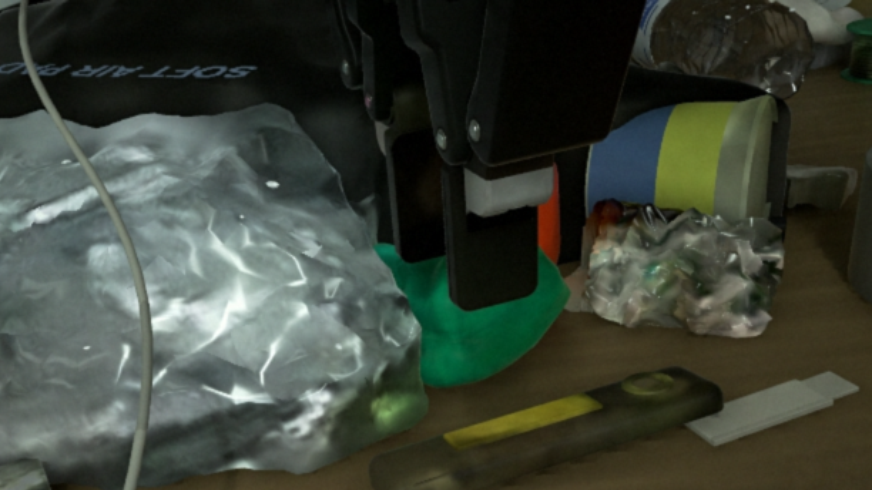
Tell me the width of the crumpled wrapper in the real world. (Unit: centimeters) Probably around 4.6 centimeters.
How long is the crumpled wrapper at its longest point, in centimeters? 7.7 centimeters end to end.
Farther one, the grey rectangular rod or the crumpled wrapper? The crumpled wrapper, it's more distant.
